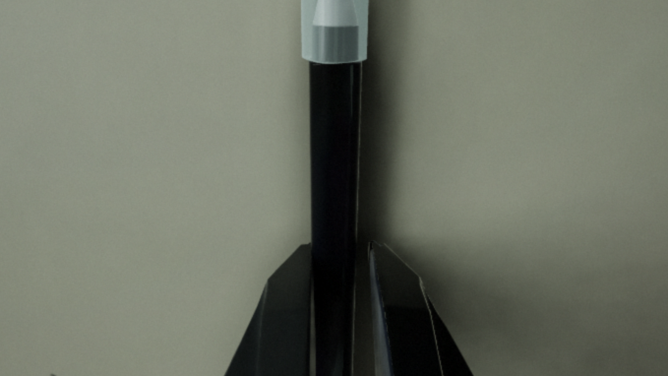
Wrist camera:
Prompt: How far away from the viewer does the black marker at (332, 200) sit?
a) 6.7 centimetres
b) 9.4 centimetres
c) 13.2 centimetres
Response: b

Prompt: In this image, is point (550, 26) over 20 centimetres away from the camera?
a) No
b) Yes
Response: a

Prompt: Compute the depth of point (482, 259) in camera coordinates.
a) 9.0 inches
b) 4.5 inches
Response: b

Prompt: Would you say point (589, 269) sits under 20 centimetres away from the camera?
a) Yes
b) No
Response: a

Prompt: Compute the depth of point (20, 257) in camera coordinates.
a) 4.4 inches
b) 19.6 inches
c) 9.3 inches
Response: a

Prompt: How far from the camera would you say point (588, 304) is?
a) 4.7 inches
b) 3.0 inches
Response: a

